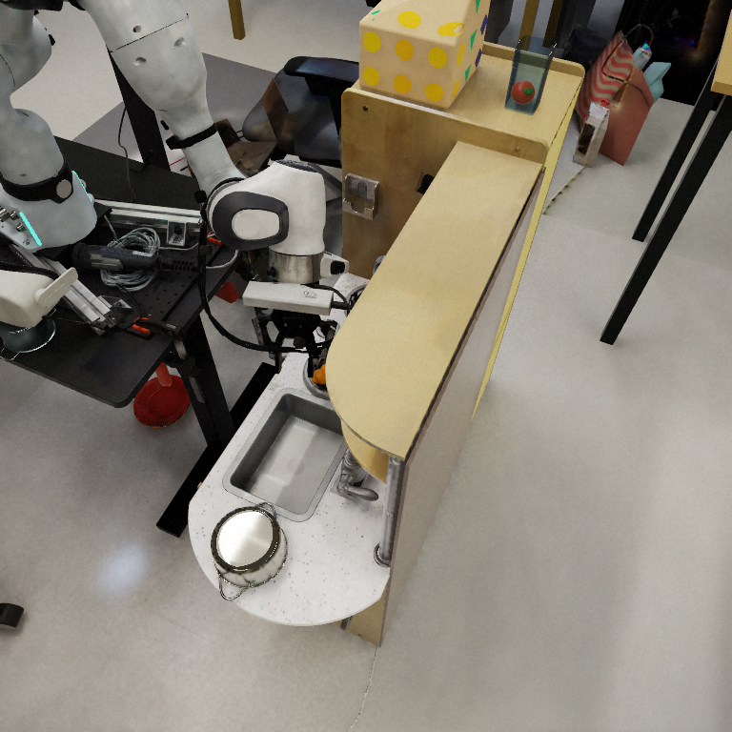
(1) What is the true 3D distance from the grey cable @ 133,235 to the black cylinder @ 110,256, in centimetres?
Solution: 10
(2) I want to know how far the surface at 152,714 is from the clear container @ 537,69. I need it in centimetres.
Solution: 156
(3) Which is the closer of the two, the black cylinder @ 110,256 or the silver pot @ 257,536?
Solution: silver pot
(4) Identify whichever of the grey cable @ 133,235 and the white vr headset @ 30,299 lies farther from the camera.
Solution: grey cable
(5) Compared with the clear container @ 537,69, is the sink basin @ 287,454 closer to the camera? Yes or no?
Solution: no
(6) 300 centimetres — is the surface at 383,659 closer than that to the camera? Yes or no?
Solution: yes
